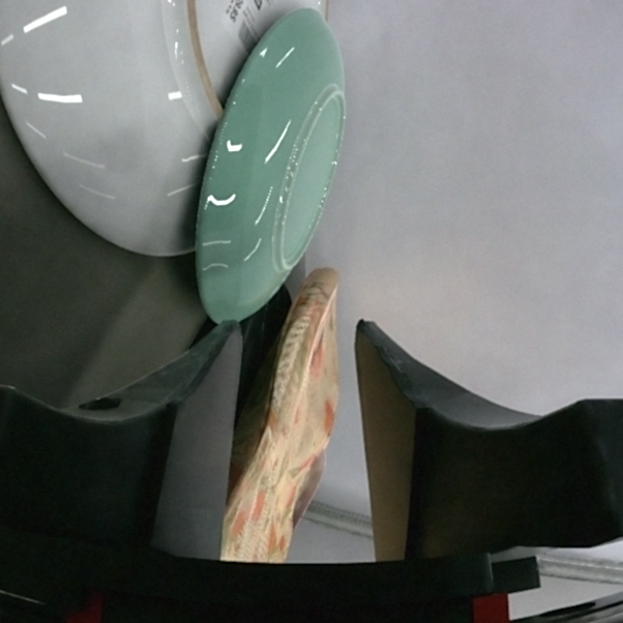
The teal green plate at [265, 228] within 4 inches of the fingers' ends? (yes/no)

yes

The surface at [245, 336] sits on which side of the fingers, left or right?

left

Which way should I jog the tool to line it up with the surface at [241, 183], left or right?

left

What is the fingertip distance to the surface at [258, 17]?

about 4.3 inches

